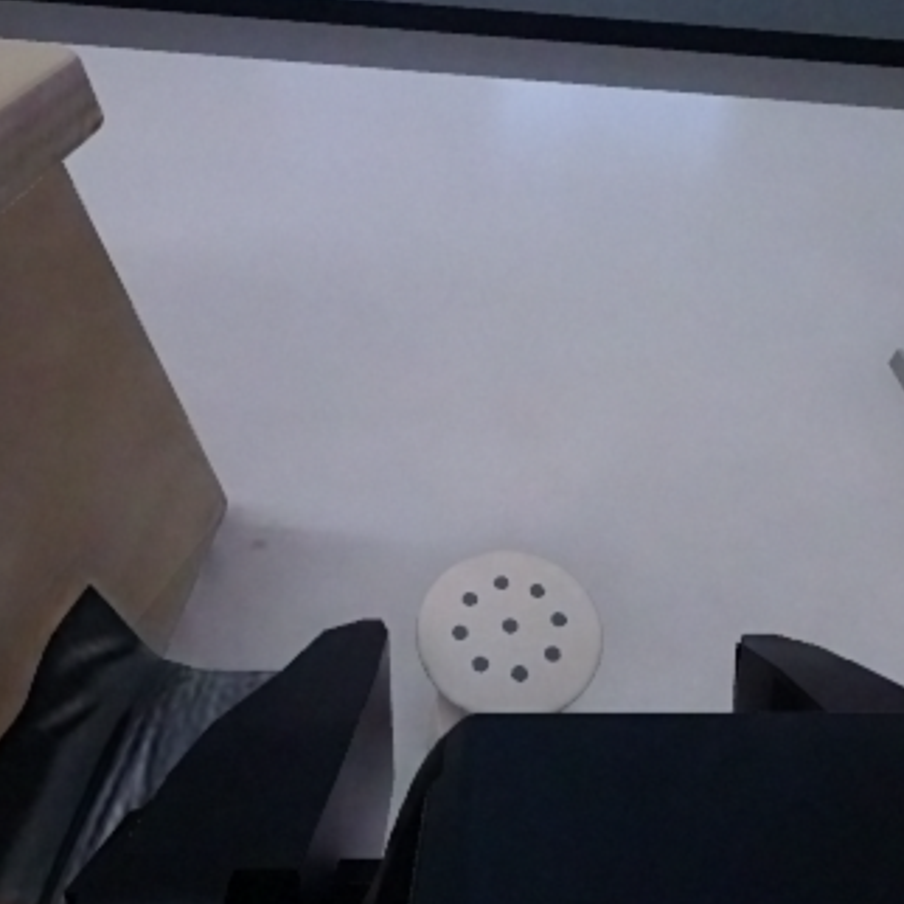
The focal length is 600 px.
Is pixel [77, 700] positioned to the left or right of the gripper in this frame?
For alignment with pixel [77, 700], the direction of travel is left.

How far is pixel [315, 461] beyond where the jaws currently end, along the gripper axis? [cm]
The forward offset of pixel [315, 461] from the gripper's fingertips along the approach axis is 9.2 cm.

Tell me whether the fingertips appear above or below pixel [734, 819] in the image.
The fingertips appear above pixel [734, 819] in the image.

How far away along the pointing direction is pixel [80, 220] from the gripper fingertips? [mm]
Ignoring sideways offset, pixel [80, 220] is ahead of the fingertips along the approach axis by 23 mm.

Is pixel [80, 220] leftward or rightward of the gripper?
Compared with the jaws, pixel [80, 220] is off to the left.

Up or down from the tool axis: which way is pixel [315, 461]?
In the gripper's frame, the vertical direction toward pixel [315, 461] is up.

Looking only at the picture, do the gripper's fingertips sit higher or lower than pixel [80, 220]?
The gripper's fingertips are lower in the picture.

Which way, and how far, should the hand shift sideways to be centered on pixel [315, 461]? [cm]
Compared with the fingertips, pixel [315, 461] sits off to the side by 6.4 cm left.

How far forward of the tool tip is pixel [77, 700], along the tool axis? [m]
Along where the gripper points, the separation between its tips and pixel [77, 700] is 0.012 m.

